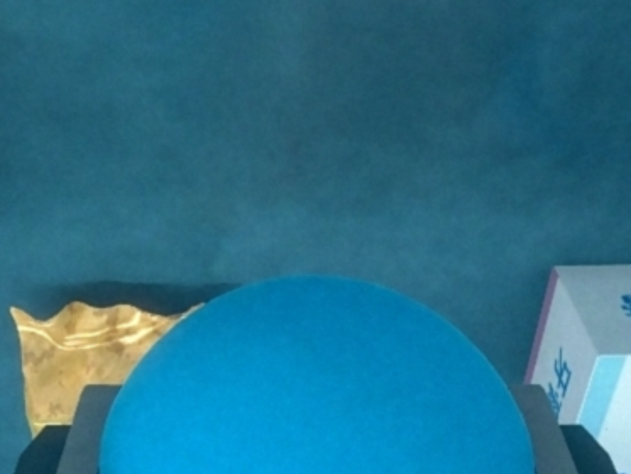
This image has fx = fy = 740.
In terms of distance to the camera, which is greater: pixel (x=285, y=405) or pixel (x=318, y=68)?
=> pixel (x=318, y=68)
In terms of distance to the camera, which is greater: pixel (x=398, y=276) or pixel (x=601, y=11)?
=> pixel (x=398, y=276)
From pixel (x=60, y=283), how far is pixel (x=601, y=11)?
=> 172mm
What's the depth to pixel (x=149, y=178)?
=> 206mm
